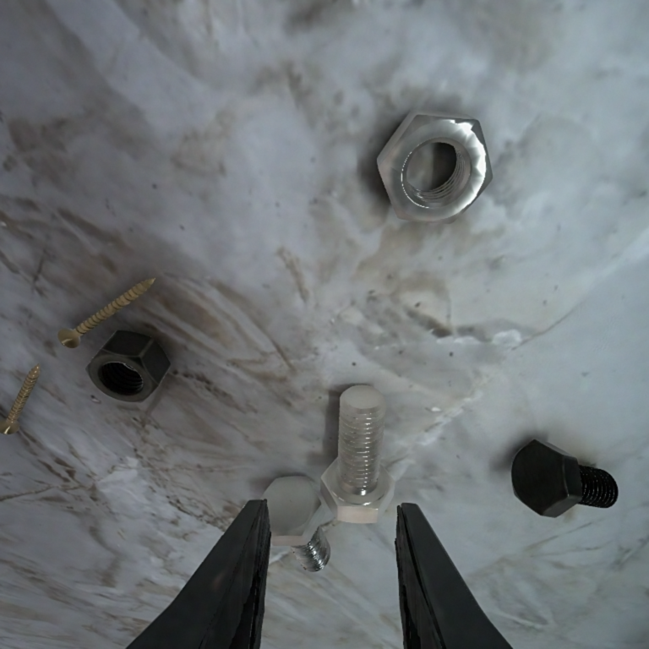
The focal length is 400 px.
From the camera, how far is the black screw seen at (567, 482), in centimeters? Depth: 12.9 cm.
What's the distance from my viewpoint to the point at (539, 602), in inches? 8.5 in.
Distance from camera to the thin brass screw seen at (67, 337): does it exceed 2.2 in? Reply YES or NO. YES
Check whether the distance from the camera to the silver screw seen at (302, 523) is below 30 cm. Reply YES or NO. YES
